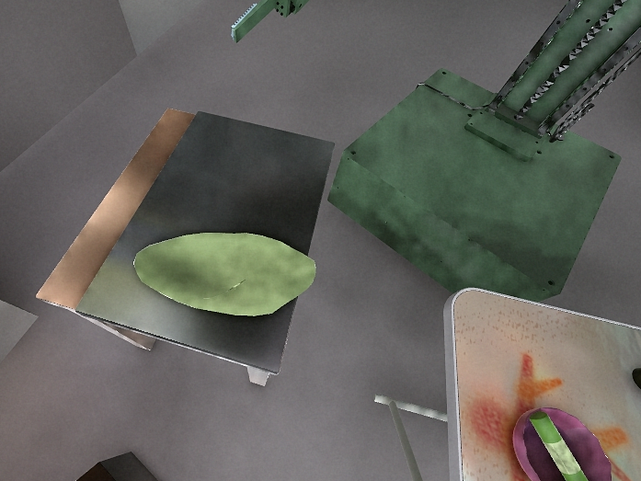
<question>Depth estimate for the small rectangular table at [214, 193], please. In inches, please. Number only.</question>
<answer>17.6</answer>
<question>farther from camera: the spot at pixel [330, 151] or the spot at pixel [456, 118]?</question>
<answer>spot at pixel [456, 118]</answer>
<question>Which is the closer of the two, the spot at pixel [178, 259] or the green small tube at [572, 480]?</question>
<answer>green small tube at [572, 480]</answer>
